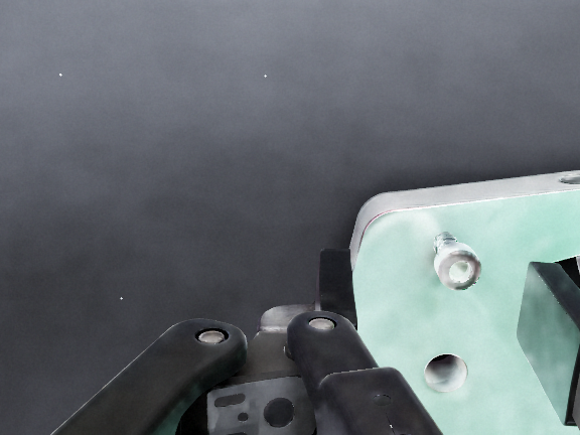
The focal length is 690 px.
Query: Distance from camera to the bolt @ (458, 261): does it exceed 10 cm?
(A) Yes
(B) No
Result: (A) Yes
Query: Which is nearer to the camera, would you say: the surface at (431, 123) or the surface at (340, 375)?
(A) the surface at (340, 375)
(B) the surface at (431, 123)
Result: (A) the surface at (340, 375)
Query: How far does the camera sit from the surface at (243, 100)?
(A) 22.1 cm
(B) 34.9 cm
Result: (A) 22.1 cm
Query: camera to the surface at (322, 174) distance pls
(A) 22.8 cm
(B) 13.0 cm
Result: (A) 22.8 cm
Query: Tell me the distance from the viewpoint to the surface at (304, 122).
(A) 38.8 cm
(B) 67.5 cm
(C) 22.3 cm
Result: (C) 22.3 cm
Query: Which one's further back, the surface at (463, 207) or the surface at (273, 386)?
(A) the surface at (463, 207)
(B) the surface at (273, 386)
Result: (A) the surface at (463, 207)
